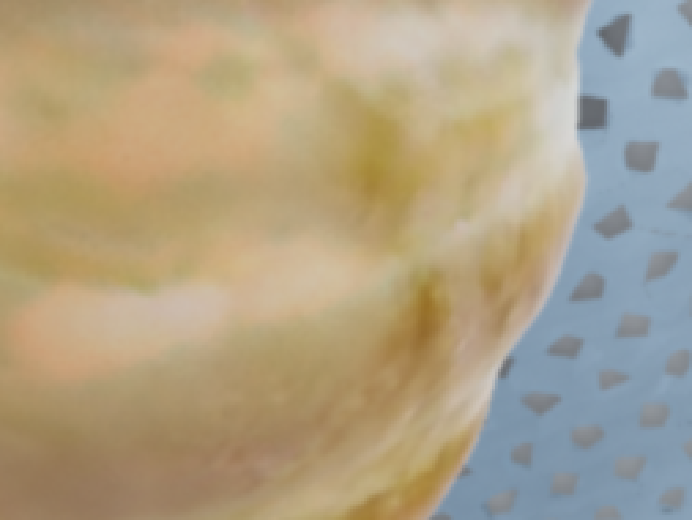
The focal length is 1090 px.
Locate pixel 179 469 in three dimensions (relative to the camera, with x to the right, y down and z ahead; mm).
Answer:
(-11, 14, 71)

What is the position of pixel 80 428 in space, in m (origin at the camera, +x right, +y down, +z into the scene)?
(-0.017, 0.011, 0.068)

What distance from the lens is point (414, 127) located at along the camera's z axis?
0.228 feet

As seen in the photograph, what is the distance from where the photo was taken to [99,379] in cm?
6.7

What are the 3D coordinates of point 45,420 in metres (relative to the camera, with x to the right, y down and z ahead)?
(-0.019, 0.010, 0.067)

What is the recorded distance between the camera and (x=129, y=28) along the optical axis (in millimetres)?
61

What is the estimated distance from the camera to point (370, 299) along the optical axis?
72 millimetres

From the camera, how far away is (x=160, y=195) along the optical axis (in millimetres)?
63

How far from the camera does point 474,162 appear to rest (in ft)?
0.243

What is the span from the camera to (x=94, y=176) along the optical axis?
0.062 m

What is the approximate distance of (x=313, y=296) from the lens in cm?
7.0

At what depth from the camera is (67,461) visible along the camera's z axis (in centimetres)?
6.9
